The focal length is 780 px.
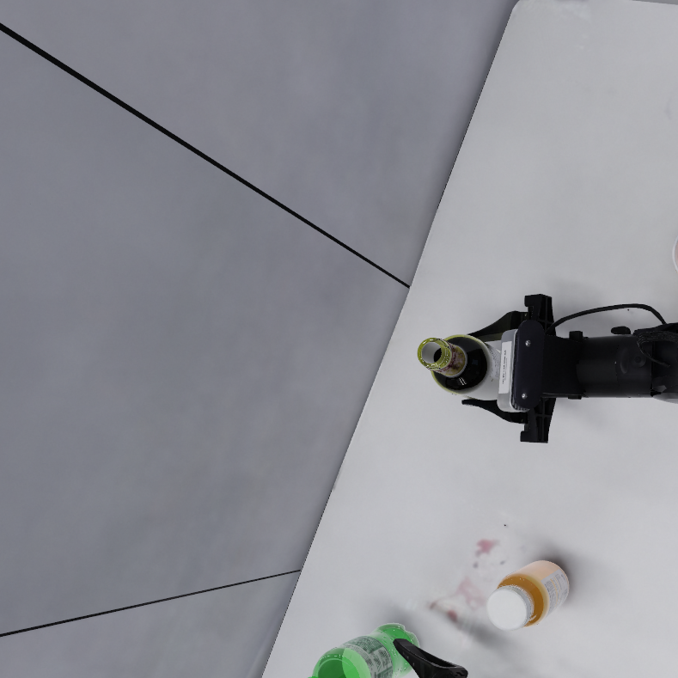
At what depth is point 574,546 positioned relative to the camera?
2.906 feet

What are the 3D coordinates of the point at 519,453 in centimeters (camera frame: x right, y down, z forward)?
(21.2, 13.5, 92.7)

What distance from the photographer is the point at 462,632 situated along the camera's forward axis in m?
0.924

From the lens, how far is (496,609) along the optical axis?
2.387ft

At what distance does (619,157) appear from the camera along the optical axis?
92.8 cm

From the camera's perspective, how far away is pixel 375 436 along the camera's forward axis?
1006mm

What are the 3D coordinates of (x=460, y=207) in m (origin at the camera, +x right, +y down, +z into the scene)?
(0.154, -0.167, 1.003)

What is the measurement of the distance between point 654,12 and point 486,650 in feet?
2.517

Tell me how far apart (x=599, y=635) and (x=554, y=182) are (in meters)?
0.521

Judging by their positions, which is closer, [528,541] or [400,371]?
[528,541]

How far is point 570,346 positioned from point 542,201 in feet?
0.988

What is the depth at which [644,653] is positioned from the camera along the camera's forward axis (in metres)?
0.841

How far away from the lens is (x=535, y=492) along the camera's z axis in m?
0.912

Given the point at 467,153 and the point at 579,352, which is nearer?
the point at 579,352

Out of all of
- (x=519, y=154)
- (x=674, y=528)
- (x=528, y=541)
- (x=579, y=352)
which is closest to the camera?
(x=579, y=352)

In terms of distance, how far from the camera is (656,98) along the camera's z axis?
3.021 ft

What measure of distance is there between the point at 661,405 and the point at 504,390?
267 millimetres
